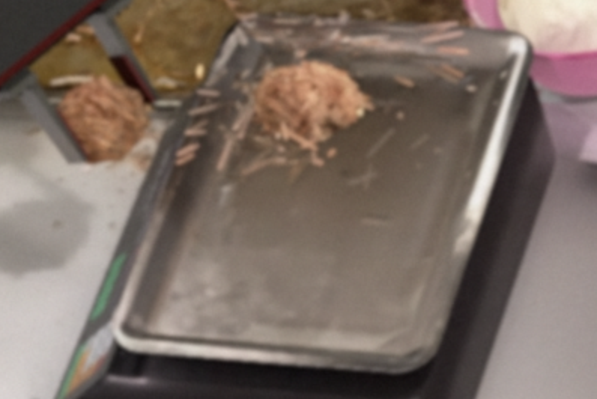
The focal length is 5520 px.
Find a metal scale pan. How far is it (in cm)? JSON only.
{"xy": [254, 274], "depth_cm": 389.7}
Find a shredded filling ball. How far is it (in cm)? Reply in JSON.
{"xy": [122, 118], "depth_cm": 391.6}
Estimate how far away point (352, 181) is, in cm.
395.1
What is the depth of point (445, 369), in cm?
386.3
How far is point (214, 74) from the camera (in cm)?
402.6
